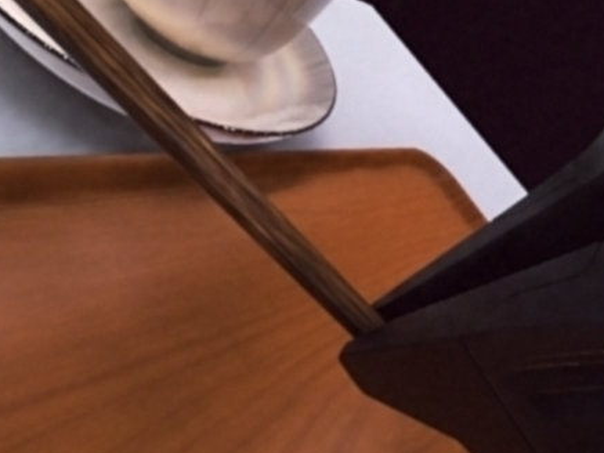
What's the distance from my viewpoint to pixel x=307, y=227 (cm)?
Answer:
From the lens, pixel x=307, y=227 is about 17.6 centimetres away.
Can you tell me which is farther away, pixel x=75, y=386 or pixel x=145, y=177?
Answer:
Checking pixel x=75, y=386 against pixel x=145, y=177, the farther from the camera turns out to be pixel x=145, y=177.
Which is nearer to the camera, would you say: pixel x=288, y=61 or pixel x=10, y=344?
Answer:
Between pixel x=288, y=61 and pixel x=10, y=344, the one more in the foreground is pixel x=10, y=344.
What's the range from the camera to pixel x=365, y=305 (cm)?
Answer:
The distance from the camera to pixel x=365, y=305 comes out to 8.1 centimetres.
What is the direct line distance between pixel x=145, y=177 and pixel x=10, y=344 (cm)?
Answer:
The estimated distance from pixel x=10, y=344 to pixel x=145, y=177 is 6.6 centimetres.
